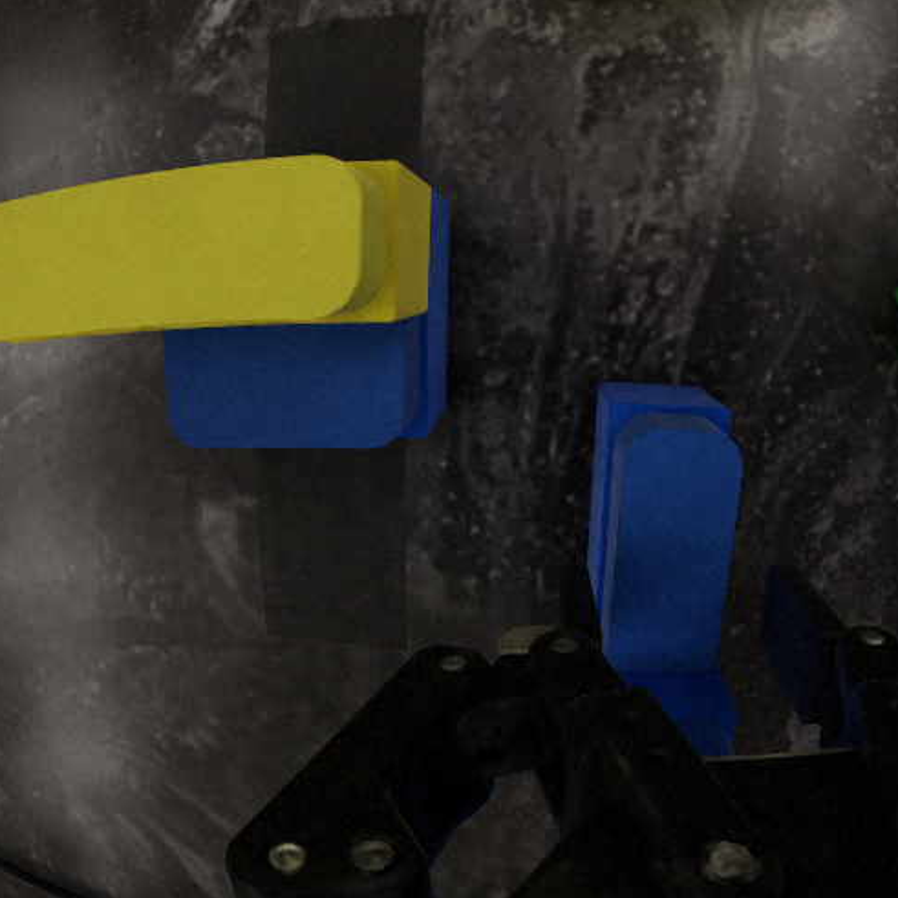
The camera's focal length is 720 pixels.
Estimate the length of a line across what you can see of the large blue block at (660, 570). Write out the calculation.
True span ≈ 7.7 cm
Edges: (655, 670), (672, 386)
Span in pixels = √((672 - 655)² + (670 - 386)²) = 285 px
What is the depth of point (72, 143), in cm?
17.6
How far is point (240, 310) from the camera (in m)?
0.110
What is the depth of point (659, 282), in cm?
19.9
